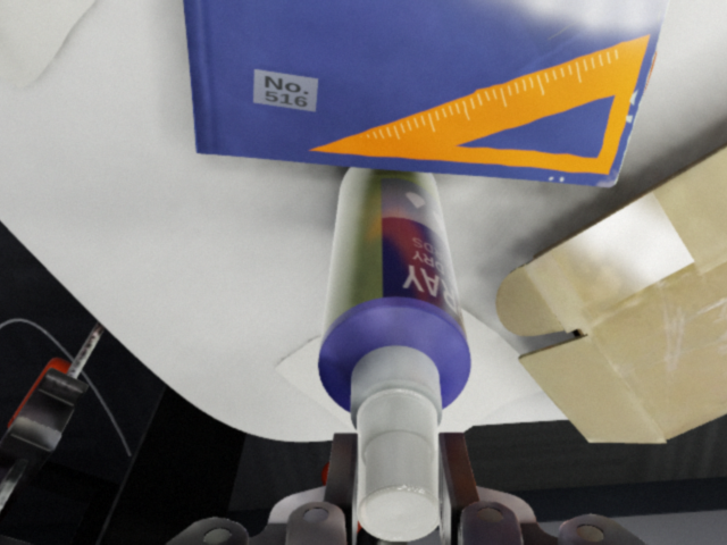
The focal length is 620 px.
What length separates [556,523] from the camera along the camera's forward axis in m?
1.429

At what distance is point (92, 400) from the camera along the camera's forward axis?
1372 millimetres

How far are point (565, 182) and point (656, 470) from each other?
4.742 ft

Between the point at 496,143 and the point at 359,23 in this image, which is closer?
the point at 359,23

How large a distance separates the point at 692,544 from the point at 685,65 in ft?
4.575

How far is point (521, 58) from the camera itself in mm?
241

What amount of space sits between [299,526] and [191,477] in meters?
0.402

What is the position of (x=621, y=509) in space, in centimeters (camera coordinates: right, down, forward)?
(60.6, 55.5, 143.6)

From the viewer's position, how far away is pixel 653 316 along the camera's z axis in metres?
0.278

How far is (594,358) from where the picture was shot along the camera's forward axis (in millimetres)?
293

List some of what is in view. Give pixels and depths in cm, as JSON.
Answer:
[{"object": "bottle", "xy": [373, 346], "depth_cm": 19.5}]

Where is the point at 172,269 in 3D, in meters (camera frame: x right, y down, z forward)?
(-0.106, -0.002, 0.348)

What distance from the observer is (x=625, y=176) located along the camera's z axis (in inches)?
12.36

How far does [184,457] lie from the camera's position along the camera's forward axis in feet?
1.650

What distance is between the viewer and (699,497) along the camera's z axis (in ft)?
4.714

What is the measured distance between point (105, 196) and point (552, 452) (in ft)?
4.388

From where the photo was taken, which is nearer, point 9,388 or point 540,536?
point 540,536

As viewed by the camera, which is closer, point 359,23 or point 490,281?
point 359,23
